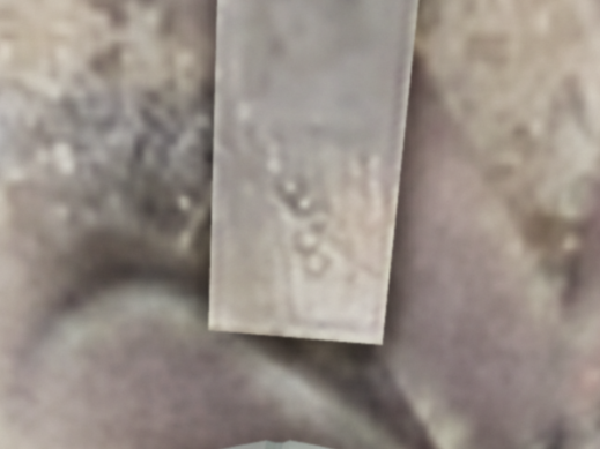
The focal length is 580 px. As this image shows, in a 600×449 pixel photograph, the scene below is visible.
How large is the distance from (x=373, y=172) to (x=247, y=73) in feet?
0.129

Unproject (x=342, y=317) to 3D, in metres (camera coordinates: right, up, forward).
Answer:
(0.011, -0.025, 0.151)

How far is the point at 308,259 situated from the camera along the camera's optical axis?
0.149 meters

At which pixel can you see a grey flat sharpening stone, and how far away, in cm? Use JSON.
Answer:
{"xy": [334, 95], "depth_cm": 14.3}

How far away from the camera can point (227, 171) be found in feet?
0.476

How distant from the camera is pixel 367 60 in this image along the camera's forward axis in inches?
5.59

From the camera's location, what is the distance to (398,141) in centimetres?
14.5

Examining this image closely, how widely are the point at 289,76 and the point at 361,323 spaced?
6.6 cm

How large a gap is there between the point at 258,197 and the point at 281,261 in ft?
0.057

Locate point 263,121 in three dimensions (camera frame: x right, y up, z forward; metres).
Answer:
(-0.009, 0.025, 0.143)

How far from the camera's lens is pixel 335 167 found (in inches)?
5.73

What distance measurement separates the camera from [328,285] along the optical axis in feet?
0.492

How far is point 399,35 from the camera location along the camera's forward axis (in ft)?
0.463

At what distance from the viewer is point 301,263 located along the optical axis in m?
0.149

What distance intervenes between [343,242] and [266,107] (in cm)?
3.9
